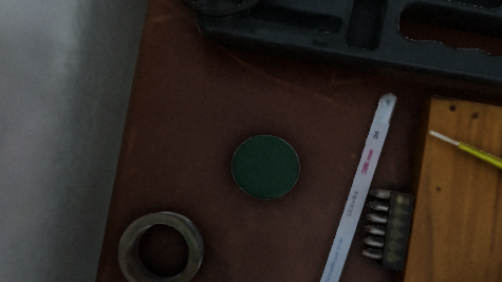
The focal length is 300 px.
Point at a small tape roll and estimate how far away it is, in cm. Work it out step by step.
Pixel: (128, 258)
Edge pixels: (117, 253), (203, 253)
Size in the image = 203 − 117 = 86 px
Real size ≈ 5.1 cm
Depth = focal length × real size / size in the image = 300 × 5.1 / 86 = 17.8 cm
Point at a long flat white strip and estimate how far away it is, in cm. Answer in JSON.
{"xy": [372, 156], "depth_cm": 19.6}
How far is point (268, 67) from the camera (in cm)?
20.2
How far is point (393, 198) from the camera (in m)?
0.188
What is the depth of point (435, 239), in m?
0.185
